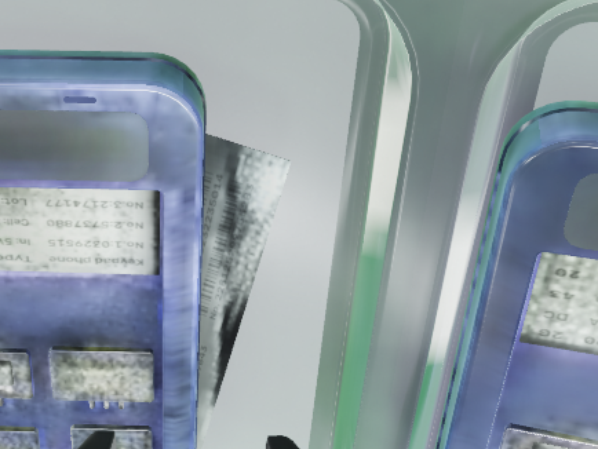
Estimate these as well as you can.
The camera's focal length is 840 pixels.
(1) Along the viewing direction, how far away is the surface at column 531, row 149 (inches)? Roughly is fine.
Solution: 4 inches
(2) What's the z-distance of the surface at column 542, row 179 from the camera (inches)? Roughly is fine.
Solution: 4 inches
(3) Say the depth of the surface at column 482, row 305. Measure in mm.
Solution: 117 millimetres
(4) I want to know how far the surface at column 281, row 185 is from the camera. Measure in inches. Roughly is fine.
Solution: 5 inches
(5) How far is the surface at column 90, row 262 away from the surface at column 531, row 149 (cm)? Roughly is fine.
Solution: 7 centimetres
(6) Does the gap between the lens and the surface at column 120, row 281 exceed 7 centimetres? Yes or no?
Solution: yes
